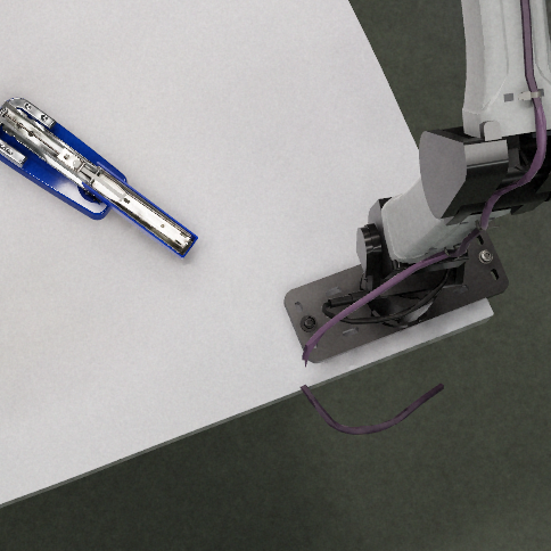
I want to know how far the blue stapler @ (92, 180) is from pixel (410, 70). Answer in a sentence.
It's about 0.89 m.
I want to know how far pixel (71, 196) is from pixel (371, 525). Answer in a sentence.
It's about 0.79 m.
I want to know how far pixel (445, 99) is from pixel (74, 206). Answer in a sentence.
It's about 0.90 m.
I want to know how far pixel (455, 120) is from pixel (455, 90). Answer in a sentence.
It's about 0.04 m.
